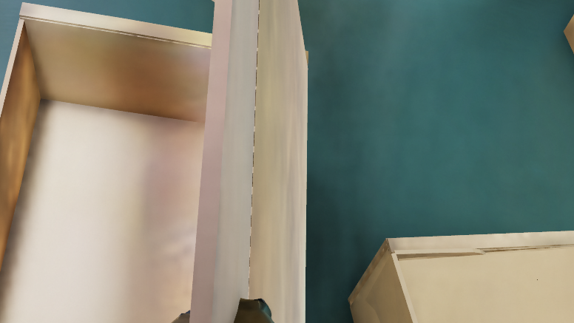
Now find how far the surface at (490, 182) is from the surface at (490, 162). That's roughly 1.4 cm.
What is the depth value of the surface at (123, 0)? It's 38.6 cm away.
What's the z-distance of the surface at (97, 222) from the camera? 27.9 cm.
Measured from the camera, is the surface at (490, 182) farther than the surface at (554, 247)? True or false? True
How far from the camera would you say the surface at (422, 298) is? It's roughly 24.3 cm from the lens.
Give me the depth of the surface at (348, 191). It's 33.8 cm away.
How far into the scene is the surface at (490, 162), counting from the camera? That's 36.9 cm.
